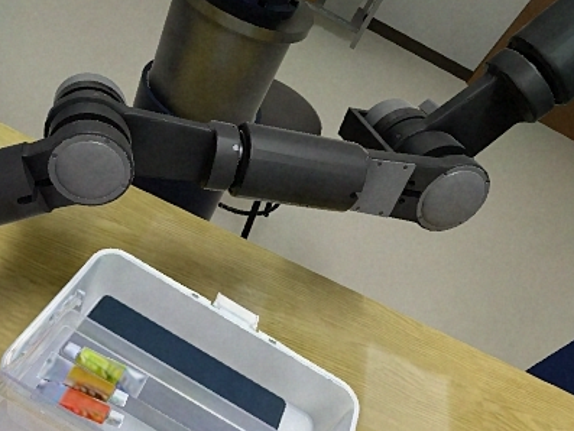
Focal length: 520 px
The ochre paint tube at (100, 388) lies at roughly 348 mm from the camera.
Of the spot at pixel (287, 385) and the spot at pixel (19, 210), the camera is closer to the spot at pixel (19, 210).
The estimated depth of the yellow-green paint tube at (93, 359) from the camera is 361 mm.
The depth gap between the spot at pixel (393, 352) and the farther spot at pixel (407, 295) is 1298 mm.
